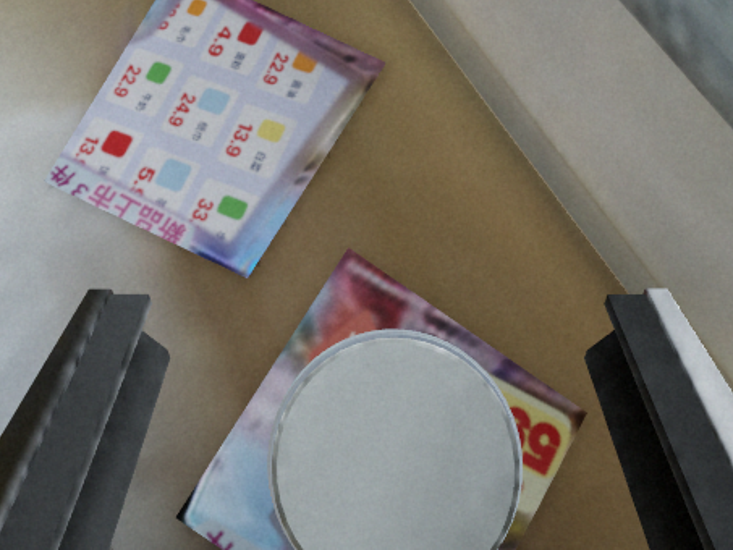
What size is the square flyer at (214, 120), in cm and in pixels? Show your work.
Real size: about 14.0 cm
Edge pixels: (147, 231), (281, 13)
Size in the image = sqrt((281 - 147)^2 + (231 - 13)^2) = 256 px
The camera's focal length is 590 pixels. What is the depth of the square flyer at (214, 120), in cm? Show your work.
Distance from the camera = focal length * real size / size in the image = 590 * 14.0 / 256 = 32.3 cm
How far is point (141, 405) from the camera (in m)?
0.116
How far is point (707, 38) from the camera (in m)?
0.148
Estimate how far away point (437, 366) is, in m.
0.145
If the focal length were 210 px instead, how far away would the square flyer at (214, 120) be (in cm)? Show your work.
Distance from the camera = focal length * real size / size in the image = 210 * 14.0 / 256 = 11.5 cm
